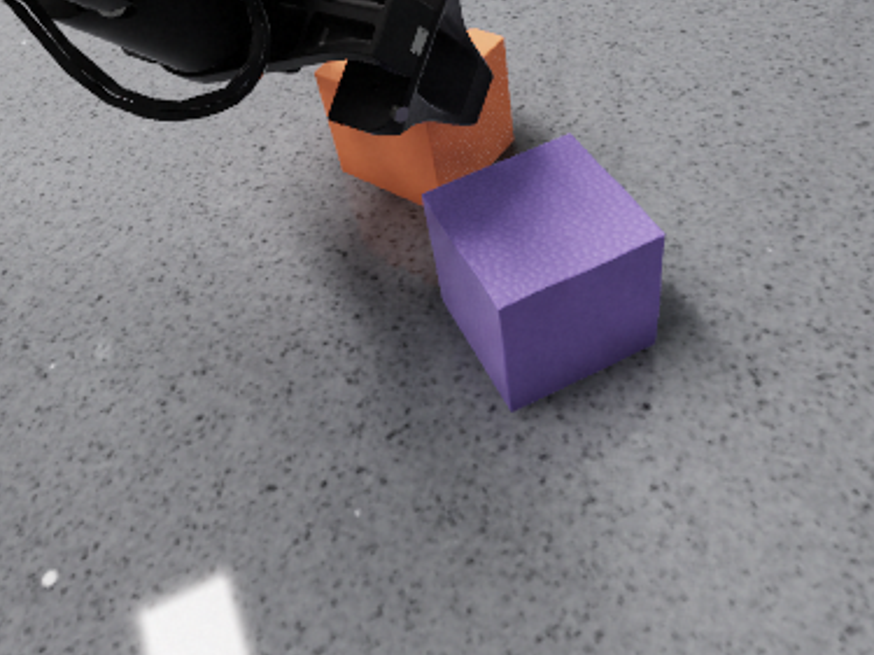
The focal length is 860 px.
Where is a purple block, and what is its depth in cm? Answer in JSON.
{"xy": [504, 243], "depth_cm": 28.5}
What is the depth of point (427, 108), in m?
0.268
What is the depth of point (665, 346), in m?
0.321
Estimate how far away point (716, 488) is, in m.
0.281
